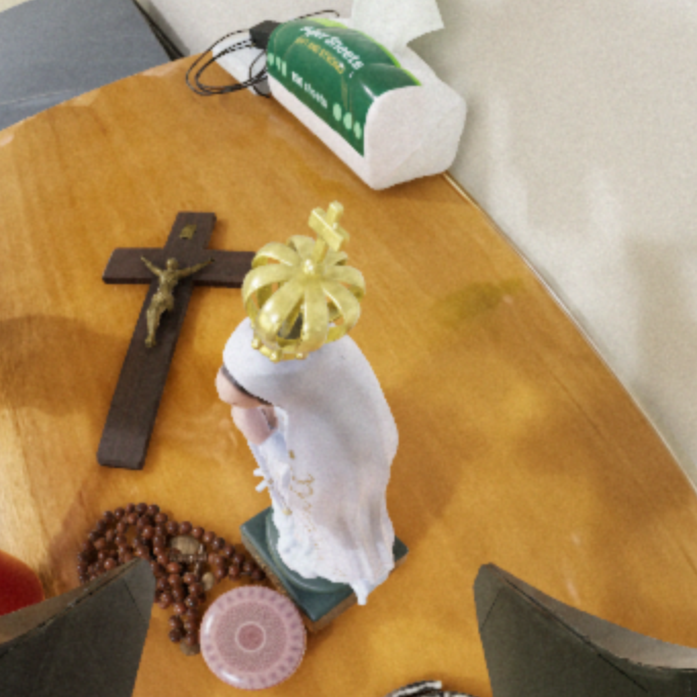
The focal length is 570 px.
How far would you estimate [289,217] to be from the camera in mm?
540

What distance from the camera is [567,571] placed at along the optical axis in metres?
0.364

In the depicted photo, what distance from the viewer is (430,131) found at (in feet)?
1.724

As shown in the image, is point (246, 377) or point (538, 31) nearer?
point (246, 377)

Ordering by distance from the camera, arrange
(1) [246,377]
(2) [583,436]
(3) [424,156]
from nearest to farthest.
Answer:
(1) [246,377], (2) [583,436], (3) [424,156]

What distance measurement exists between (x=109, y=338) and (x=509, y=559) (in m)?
0.365

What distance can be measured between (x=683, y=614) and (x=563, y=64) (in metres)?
0.432

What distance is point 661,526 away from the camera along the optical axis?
384 millimetres

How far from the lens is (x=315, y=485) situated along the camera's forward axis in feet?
0.570

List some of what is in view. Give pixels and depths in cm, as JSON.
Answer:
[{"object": "brown bead rosary", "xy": [182, 544], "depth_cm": 36.2}, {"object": "dark wooden crucifix", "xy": [150, 364], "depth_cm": 43.4}]

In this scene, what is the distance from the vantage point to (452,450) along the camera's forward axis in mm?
413

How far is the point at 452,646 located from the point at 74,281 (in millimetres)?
448

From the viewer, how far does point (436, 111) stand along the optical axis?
1.689 ft

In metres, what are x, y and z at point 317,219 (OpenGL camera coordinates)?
(-0.005, 0.024, -0.103)

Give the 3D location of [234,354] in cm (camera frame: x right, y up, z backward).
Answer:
(-2.6, -0.1, -12.8)

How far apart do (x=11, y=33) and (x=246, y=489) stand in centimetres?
175.0

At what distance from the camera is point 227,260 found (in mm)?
493

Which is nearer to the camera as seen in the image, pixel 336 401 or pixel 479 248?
pixel 336 401
